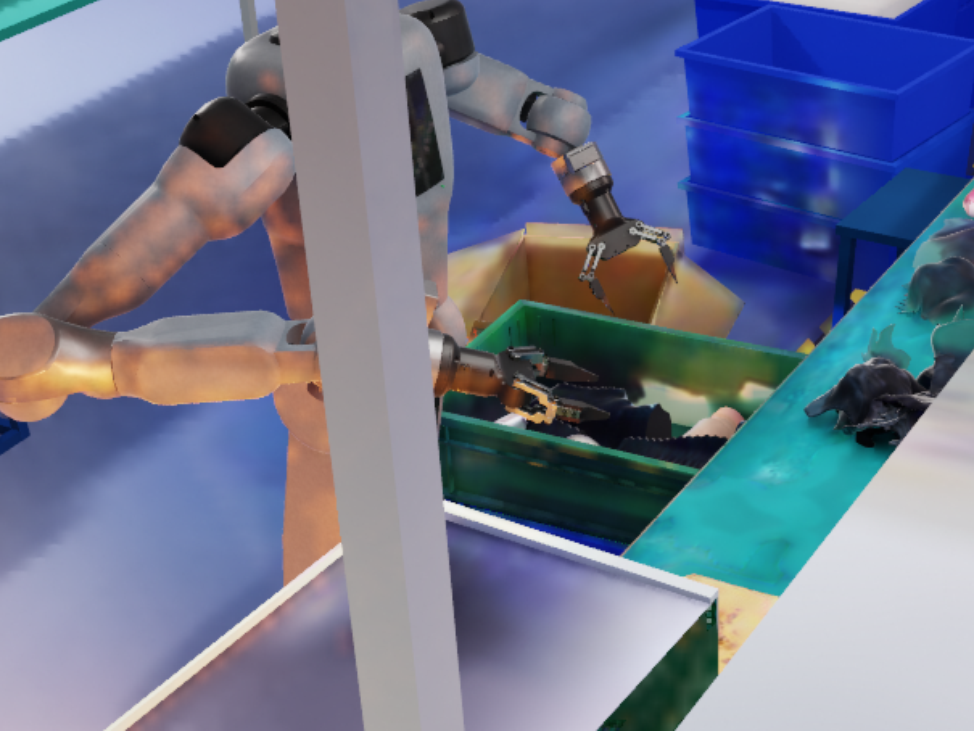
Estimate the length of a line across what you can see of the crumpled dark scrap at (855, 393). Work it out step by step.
True size ≈ 13.9 cm
Opposite edges: (809, 416), (906, 370)
Size in the image = √((906 - 809)² + (416 - 370)²) = 107 px
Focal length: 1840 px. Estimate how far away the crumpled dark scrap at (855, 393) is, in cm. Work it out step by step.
Depth = focal length · true size / size in the image = 1840 · 13.9 / 107 = 239.0 cm
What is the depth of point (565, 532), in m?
2.956
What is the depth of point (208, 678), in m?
1.389
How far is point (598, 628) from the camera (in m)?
1.411
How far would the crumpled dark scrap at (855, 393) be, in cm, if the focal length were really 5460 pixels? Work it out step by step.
Depth = focal length · true size / size in the image = 5460 · 13.9 / 107 = 709.3 cm
